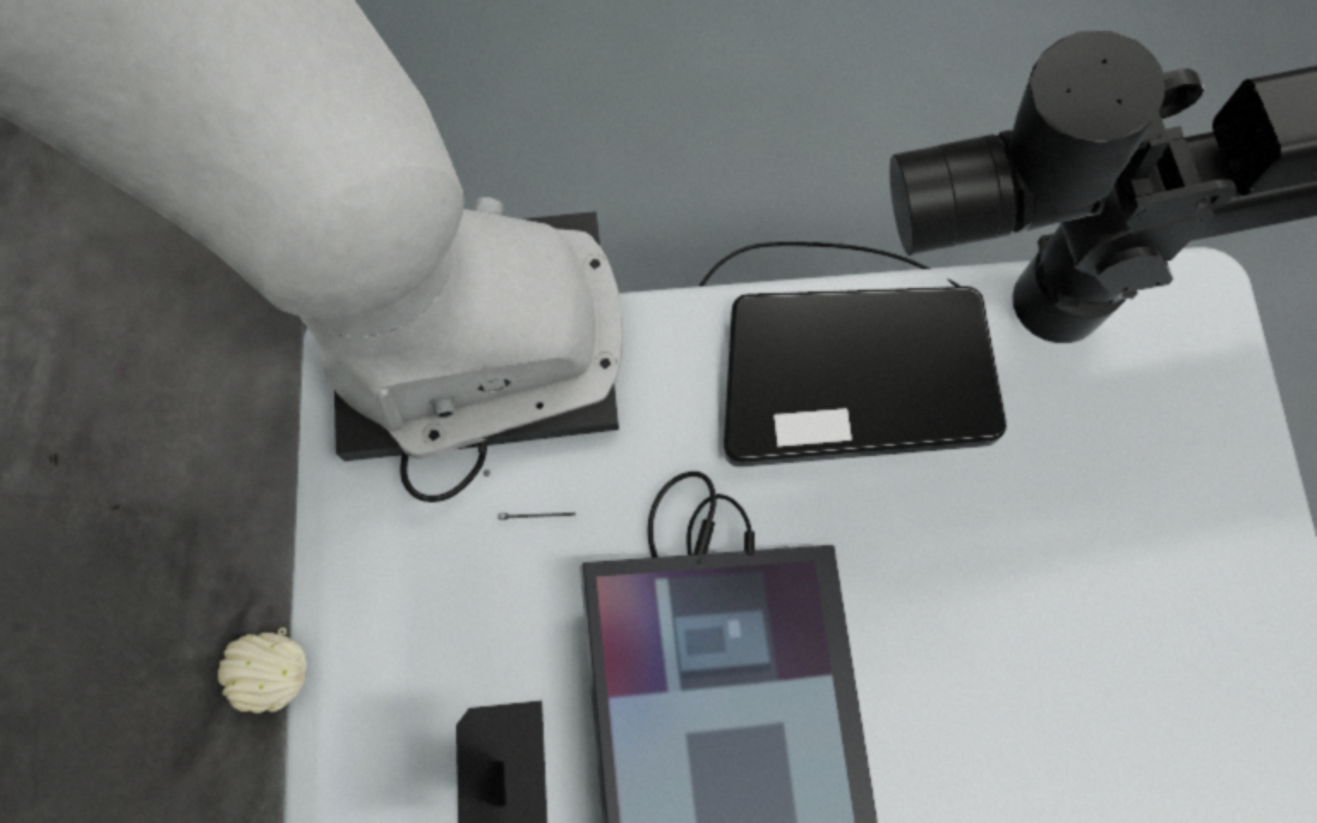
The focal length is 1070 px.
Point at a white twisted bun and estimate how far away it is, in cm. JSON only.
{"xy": [244, 678], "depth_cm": 71.2}
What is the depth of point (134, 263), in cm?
83.9
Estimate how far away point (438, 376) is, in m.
0.702
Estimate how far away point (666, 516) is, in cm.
76.5
